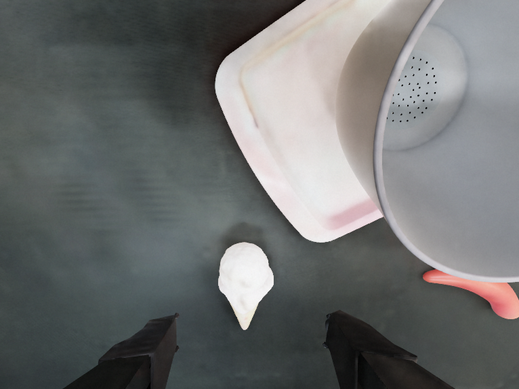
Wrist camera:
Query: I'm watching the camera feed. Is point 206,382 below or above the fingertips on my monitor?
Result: Below
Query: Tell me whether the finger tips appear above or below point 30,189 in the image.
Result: Below
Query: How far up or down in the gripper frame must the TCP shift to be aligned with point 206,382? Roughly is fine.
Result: 21 centimeters down
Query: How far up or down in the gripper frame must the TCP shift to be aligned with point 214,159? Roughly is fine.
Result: 3 centimeters up
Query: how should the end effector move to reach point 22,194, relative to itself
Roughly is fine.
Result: 16 centimeters to the left, 0 centimeters up, 11 centimeters forward
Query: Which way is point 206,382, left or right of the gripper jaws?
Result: Left
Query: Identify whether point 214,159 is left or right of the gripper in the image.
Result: Left
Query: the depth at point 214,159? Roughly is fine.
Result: 21 centimeters
